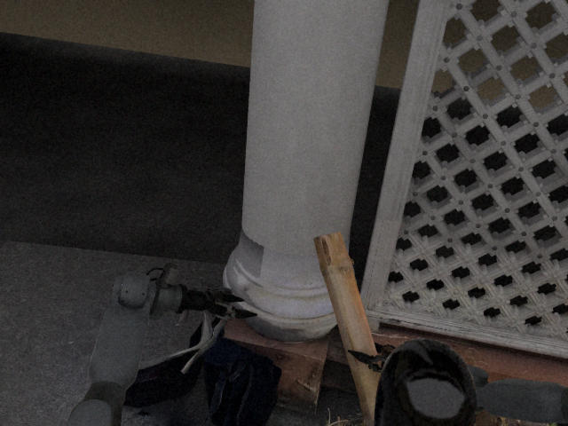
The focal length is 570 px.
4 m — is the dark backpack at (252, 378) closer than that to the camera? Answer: Yes.
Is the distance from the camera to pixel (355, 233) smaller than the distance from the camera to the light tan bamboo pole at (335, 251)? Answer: No.
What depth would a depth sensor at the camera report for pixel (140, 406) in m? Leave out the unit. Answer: 2.05
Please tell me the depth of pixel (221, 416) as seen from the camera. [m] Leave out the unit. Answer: 1.99
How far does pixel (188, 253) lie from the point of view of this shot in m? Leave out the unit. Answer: 2.91
